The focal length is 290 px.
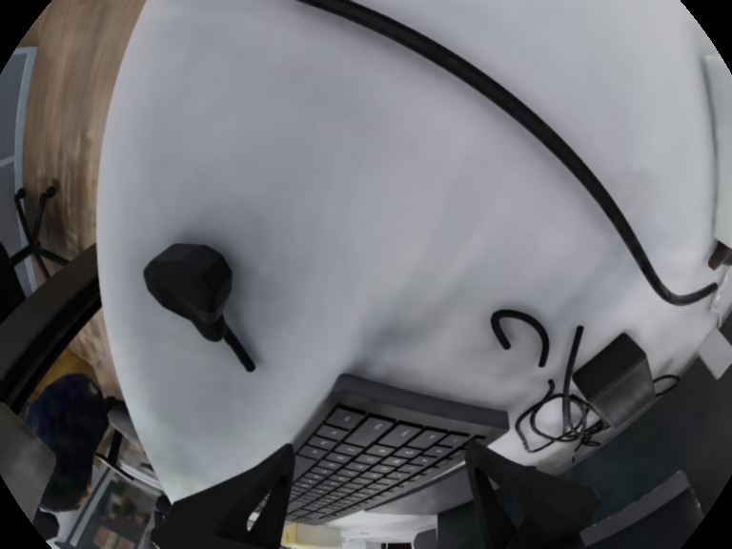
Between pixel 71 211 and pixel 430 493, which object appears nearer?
pixel 430 493

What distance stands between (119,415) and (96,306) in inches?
29.27

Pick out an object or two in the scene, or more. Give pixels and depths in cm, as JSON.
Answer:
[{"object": "black cord", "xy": [335, 6], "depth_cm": 5.0}, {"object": "chair", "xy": [58, 260], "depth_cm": 83.3}, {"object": "loose black plug", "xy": [191, 283], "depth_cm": 9.4}, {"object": "black keyboard", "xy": [338, 459], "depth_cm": 18.2}, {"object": "black power adapter", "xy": [622, 380], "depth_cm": 13.1}]

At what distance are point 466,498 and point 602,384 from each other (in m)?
0.296

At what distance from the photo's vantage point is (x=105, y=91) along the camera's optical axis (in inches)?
23.37

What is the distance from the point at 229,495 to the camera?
6.7cm

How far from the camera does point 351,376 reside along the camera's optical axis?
150mm

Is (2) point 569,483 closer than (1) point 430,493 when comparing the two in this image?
Yes

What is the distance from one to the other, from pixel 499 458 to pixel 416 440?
79 millimetres

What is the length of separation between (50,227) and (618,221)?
1.937 meters

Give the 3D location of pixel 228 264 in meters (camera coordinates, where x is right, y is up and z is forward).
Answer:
(-0.059, 0.004, 0.114)

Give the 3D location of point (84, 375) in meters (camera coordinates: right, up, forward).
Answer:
(-1.139, -0.407, 0.709)

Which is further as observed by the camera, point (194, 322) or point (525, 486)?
point (194, 322)

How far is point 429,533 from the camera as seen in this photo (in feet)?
1.487

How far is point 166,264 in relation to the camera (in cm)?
9.1

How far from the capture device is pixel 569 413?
18.1 cm

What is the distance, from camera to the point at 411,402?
0.502ft

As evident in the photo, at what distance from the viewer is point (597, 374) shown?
147 millimetres
